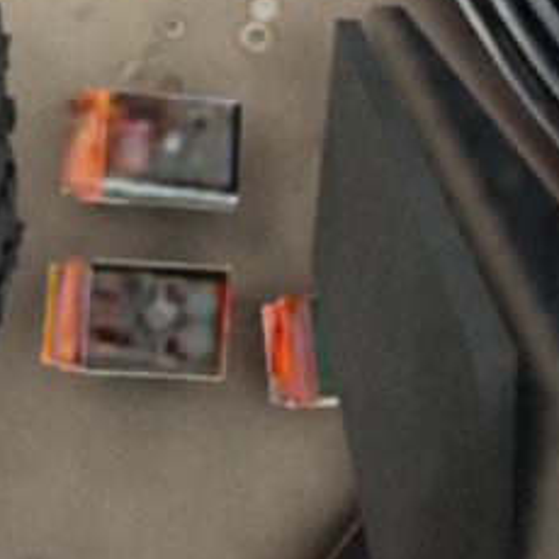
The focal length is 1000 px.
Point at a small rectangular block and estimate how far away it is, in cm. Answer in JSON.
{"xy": [108, 319], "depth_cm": 10.5}
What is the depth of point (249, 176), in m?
0.116
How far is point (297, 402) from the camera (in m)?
0.106
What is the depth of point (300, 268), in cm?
11.5
